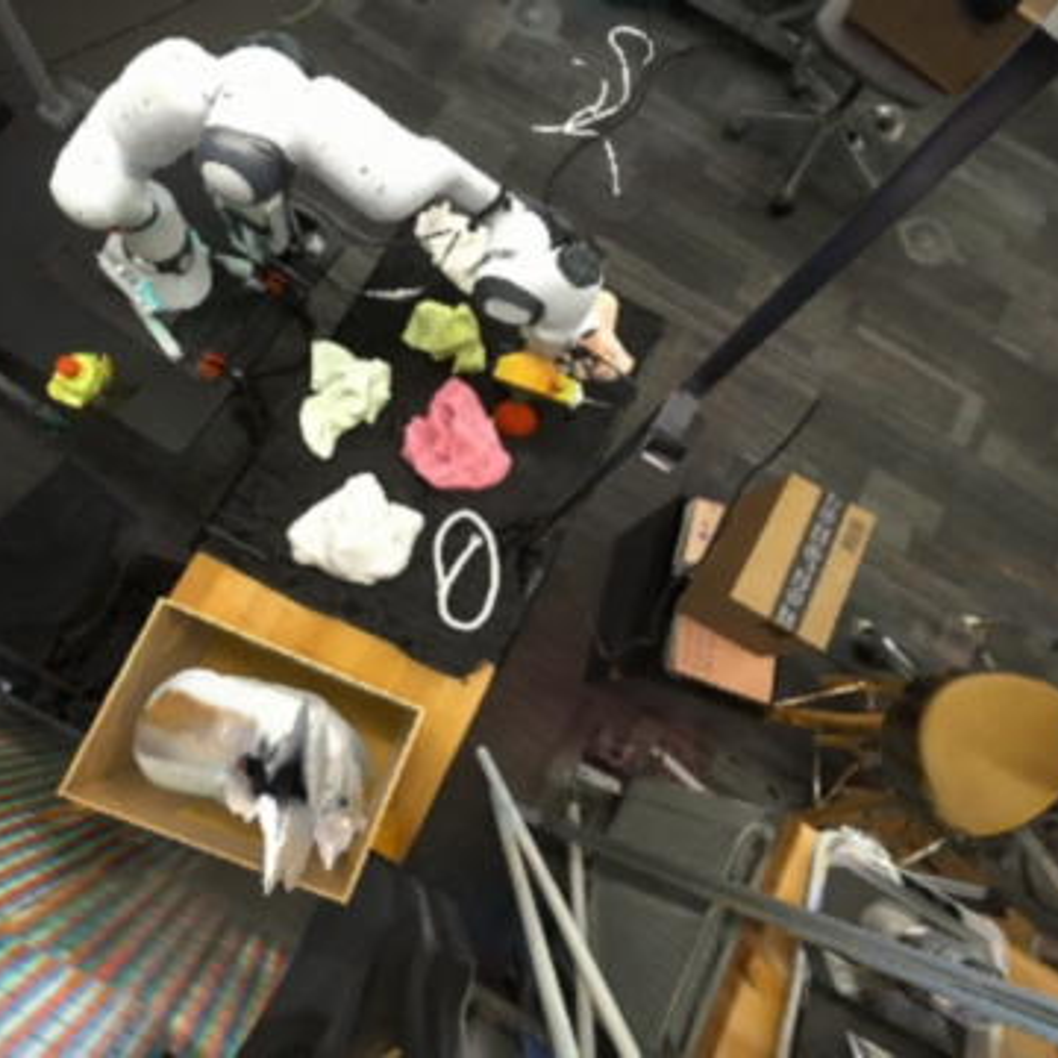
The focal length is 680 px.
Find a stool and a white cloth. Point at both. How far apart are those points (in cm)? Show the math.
Stool: pixel (980, 771), depth ~ 140.1 cm
White cloth: pixel (333, 542), depth ~ 121.0 cm
Offset across the image ~ 138.8 cm
Depth offset = 140.1 - 121.0 = 19.1 cm
Total distance = sqrt(offset across the image**2 + depth offset**2) = sqrt(138.8**2 + 19.1**2) = 140.1 cm
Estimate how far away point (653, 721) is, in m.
2.133
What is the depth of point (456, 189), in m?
0.958
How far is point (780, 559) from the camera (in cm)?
143.0
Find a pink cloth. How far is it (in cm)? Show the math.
Position in the image: (456, 442)
Edge pixels: (427, 414), (496, 483)
Size in the image = sqrt((496 - 427)**2 + (483 - 414)**2) = 98 px
Physical size ~ 18.7 cm
Distance from the camera = focal length * physical size / size in the image = 680 * 18.7 / 98 = 129.8 cm
